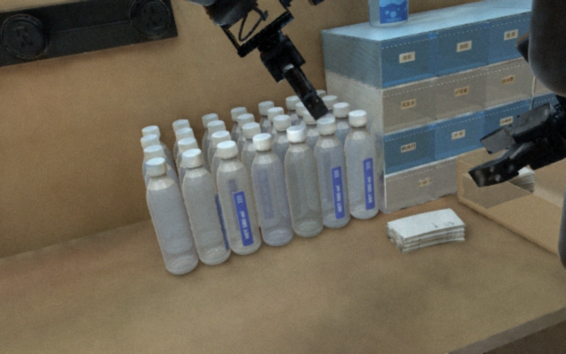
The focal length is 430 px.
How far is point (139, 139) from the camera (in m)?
0.878
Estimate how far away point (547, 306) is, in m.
0.572
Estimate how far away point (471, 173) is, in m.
0.574
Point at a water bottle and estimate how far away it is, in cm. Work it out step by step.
Pixel: (329, 185)
Edge pixels: (327, 133), (339, 227)
Apparent size = √((339 - 327)² + (227 - 133)²) = 95 px
True size ≈ 17.8 cm
Depth = focal length · true size / apparent size = 430 · 17.8 / 95 = 80.6 cm
